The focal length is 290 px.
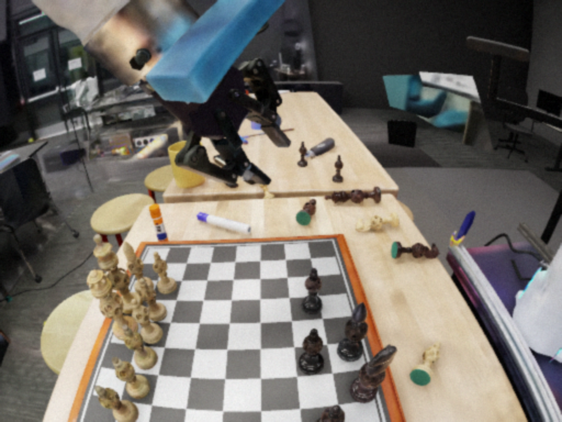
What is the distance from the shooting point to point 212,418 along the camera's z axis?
0.24m

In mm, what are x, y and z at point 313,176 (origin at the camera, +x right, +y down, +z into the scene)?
(84, -90, 747)

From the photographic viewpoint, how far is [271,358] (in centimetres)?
30.2

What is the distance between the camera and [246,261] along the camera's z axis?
448mm

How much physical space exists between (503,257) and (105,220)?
1.47 metres

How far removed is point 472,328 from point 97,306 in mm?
568

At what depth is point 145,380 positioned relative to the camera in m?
0.26

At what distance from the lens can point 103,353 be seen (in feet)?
0.95

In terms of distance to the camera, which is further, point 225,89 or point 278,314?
point 278,314

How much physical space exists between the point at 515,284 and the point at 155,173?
1.71 meters

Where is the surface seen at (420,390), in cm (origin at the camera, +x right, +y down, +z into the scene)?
(16.4, 21.0, 26.8)

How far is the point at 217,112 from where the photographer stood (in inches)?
9.66

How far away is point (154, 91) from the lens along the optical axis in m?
0.21

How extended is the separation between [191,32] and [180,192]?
1.872 ft

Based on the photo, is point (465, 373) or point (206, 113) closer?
point (206, 113)

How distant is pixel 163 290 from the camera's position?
0.38m

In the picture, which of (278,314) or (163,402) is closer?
(163,402)
